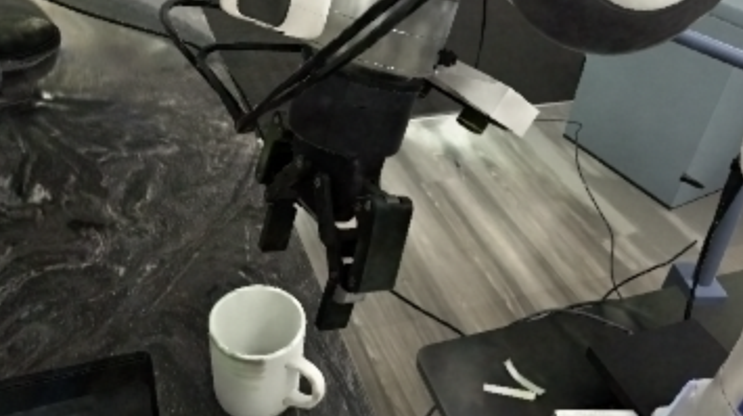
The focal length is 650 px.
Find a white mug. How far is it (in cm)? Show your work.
Location: (248, 322)
Endpoints: (241, 288), (277, 415)
Apparent span = √((277 - 241)² + (415 - 288)²) = 132 px
Physical span ≈ 11.3 cm
Distance from the camera = focal length × physical span / apparent span = 650 × 11.3 / 132 = 55.6 cm
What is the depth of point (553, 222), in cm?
224.8
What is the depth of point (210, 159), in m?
0.882
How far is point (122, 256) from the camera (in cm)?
71.6
